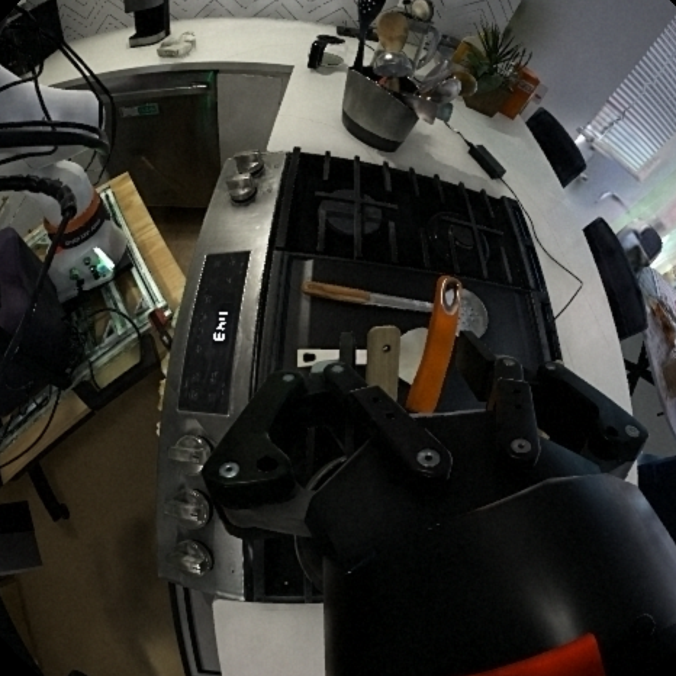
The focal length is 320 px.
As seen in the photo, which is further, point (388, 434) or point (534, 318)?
point (534, 318)

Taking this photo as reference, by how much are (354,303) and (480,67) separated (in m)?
0.909

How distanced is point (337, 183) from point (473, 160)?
0.416 metres

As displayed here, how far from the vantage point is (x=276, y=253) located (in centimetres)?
45.4

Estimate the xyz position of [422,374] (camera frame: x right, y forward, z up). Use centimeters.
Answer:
(7.7, 28.3, -3.4)

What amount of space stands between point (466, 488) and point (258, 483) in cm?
5.0

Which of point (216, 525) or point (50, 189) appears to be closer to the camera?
point (50, 189)

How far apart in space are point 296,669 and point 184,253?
1.628 metres

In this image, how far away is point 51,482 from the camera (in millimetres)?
928

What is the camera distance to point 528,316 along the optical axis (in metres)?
0.522

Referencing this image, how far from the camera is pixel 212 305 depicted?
0.445m

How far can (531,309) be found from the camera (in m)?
0.524

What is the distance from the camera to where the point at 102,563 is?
870 mm

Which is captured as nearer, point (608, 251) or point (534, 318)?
point (534, 318)

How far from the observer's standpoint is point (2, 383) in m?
0.348

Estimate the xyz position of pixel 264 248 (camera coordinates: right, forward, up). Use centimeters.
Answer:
(-11.4, 47.2, 13.8)

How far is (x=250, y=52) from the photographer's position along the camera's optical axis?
73.6 cm
